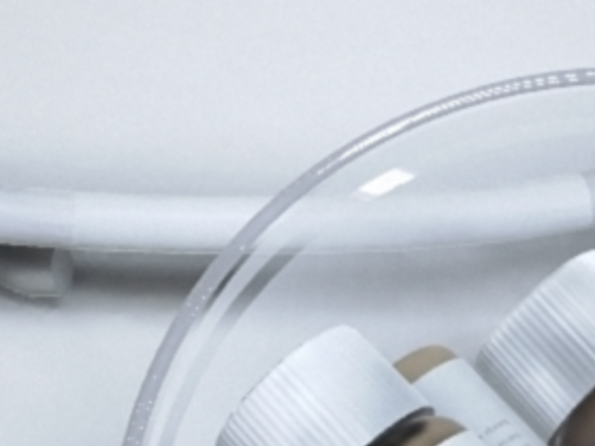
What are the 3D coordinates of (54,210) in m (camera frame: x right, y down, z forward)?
(-0.030, -0.002, 0.398)

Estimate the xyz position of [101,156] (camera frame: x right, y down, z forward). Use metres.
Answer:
(-0.026, -0.009, 0.425)

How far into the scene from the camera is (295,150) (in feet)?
1.40

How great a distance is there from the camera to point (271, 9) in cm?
43.5

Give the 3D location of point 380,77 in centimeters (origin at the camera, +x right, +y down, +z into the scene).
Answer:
(1.1, -2.0, 43.2)

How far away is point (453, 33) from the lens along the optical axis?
435 mm

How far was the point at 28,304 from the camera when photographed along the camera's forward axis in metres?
0.42

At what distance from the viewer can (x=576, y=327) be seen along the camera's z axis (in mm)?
367

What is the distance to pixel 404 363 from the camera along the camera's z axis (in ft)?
1.20

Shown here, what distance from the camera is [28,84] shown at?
0.43m

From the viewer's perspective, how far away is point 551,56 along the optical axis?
434mm

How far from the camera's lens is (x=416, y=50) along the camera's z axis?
1.422 ft
